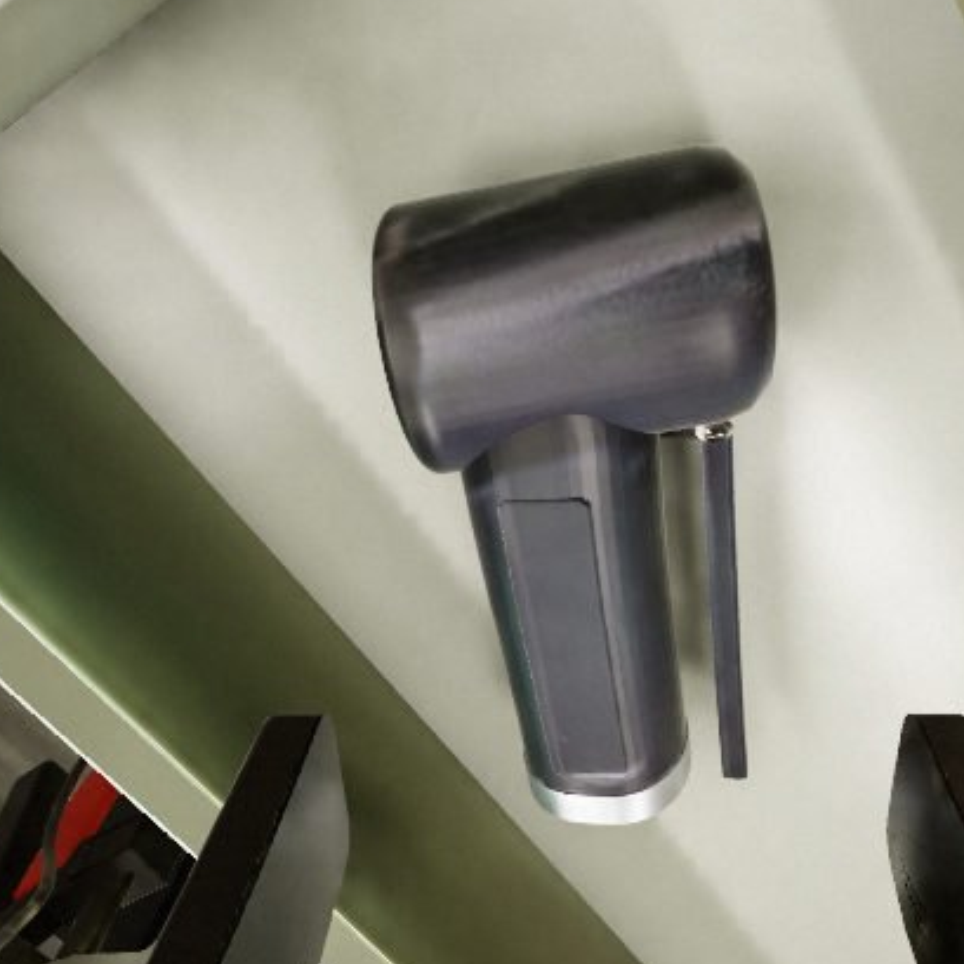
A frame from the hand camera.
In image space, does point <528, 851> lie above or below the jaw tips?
Below

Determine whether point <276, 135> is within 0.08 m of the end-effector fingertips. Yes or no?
No

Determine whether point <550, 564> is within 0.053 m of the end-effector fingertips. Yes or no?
No

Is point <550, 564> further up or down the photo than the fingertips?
Up

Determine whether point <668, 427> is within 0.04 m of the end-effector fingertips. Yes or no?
No

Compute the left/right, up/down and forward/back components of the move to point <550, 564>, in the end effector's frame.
0.014 m left, then 0.032 m down, then 0.091 m forward

